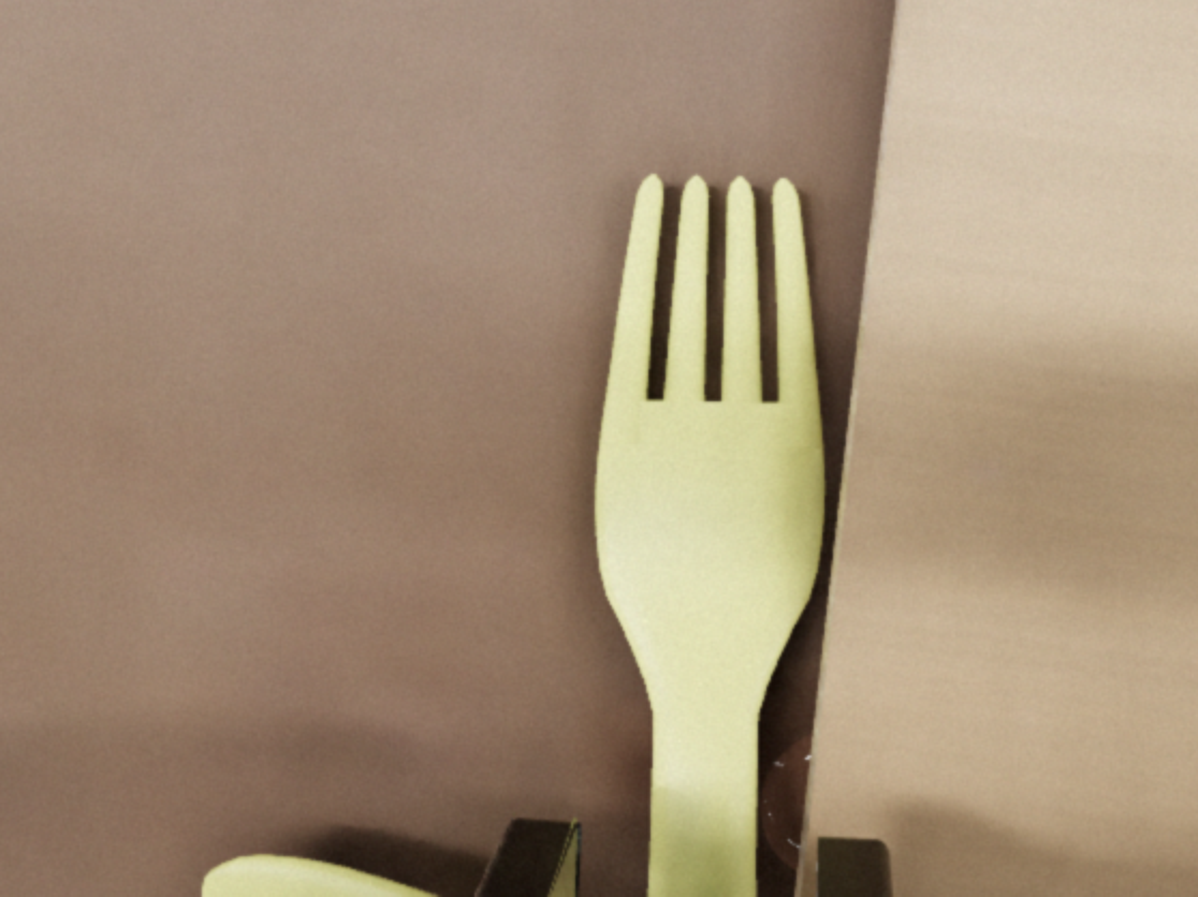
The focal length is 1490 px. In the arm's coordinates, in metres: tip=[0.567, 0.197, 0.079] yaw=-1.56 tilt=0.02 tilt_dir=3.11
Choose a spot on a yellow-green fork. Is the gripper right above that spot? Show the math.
Yellow-green fork: at (698, 597)
Going straight down, the gripper lands at: (718, 867)
Offset right in the picture ≈ -0.004 m
Offset up in the picture ≈ 0.028 m
Picture right, in the arm's axes = (cos(yaw), sin(yaw)) = (cos(-1.56), sin(-1.56)) = (0.011, -1.000)
Picture up, in the arm's axes = (-sin(yaw), cos(yaw)) = (1.000, 0.011)
Move = offset right × picture right + offset up × picture up = -0.004 × (0.011, -1.000) + 0.028 × (1.000, 0.011) = (0.028, 0.004) m
Goal = tip + move = (0.567, 0.197) + (0.028, 0.004) = (0.595, 0.201) m
Length of the move = √(0.028² + 0.004²) = 0.028 m
Lined up (within 0.02 m)? 0.028 ≥ 0.02, so no
